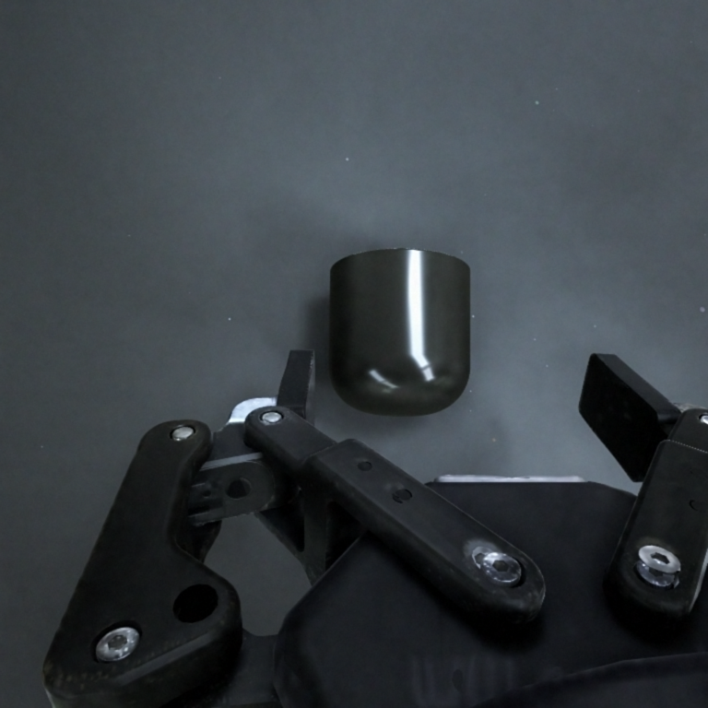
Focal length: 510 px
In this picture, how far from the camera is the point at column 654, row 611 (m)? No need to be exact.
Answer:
0.07 meters
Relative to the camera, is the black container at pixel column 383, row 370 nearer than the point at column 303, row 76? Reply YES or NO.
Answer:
YES
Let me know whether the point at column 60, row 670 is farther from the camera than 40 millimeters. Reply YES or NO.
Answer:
YES
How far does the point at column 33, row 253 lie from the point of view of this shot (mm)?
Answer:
208 millimeters
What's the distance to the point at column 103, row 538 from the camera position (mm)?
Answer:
81 millimeters
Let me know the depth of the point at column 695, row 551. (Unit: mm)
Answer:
75 millimeters
